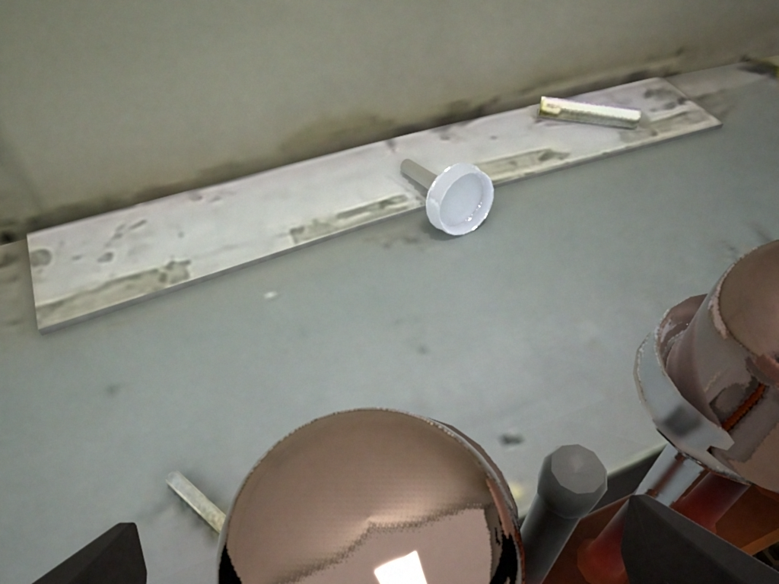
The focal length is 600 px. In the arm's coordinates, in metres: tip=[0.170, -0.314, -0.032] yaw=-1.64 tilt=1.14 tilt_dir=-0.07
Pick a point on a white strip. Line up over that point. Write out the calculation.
White strip: at (231, 225)
Going straight down, the gripper lands at: (384, 578)
Error right in the image ≈ -0.111 m
Error up in the image ≈ 0.311 m
Image right, in the arm's axes = (cos(yaw), sin(yaw)) = (cos(-1.64), sin(-1.64)) = (-0.069, -0.998)
Image up, in the arm's axes = (-sin(yaw), cos(yaw)) = (0.998, -0.069)
Move = error right · image right + error up · image up = -0.111 · (-0.069, -0.998) + 0.311 · (0.998, -0.069) = (0.318, 0.089) m
New position = tip + move = (0.170, -0.314) + (0.318, 0.089) = (0.488, -0.225) m
Distance to move = √(0.318² + 0.089²) = 0.330 m
Lined up before moving (within 0.02 m)? 0.330 ≥ 0.02, so no
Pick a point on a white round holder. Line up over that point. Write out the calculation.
White round holder: at (450, 196)
Going straight down, the gripper lands at: (384, 578)
Error right in the image ≈ 0.057 m
Error up in the image ≈ 0.312 m
Image right, in the arm's axes = (cos(yaw), sin(yaw)) = (cos(-1.64), sin(-1.64)) = (-0.069, -0.998)
Image up, in the arm's axes = (-sin(yaw), cos(yaw)) = (0.998, -0.069)
Move = error right · image right + error up · image up = 0.057 · (-0.069, -0.998) + 0.312 · (0.998, -0.069) = (0.307, -0.078) m
New position = tip + move = (0.170, -0.314) + (0.307, -0.078) = (0.477, -0.392) m
Distance to move = √(0.307² + (-0.078)²) = 0.317 m
Lined up before moving (within 0.02 m)? 0.317 ≥ 0.02, so no
